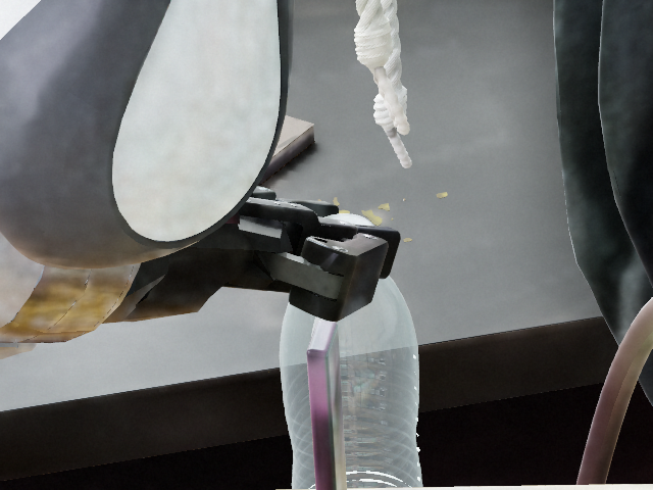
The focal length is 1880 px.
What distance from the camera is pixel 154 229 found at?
1.674 feet

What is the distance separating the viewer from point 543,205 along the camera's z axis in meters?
1.201

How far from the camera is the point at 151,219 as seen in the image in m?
0.507

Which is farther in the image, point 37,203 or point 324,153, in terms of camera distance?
point 324,153

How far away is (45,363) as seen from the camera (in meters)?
1.081

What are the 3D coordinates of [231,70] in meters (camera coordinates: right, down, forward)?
(-0.025, -0.046, 0.502)

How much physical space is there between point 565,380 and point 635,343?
1.985 ft

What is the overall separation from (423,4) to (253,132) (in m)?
0.946

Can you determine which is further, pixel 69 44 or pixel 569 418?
pixel 569 418

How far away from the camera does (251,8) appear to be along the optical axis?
0.504 meters

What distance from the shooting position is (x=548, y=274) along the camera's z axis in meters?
1.137

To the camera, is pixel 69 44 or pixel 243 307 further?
pixel 243 307

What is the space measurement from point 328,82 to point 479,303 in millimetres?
293

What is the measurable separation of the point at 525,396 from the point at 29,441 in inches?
18.54

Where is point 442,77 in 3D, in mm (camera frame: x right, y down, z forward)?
(83, -120, 1349)

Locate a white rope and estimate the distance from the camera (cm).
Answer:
(372, 42), 88.1 cm

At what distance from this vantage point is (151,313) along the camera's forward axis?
0.700 meters

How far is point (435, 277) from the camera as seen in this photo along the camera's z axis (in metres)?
1.139
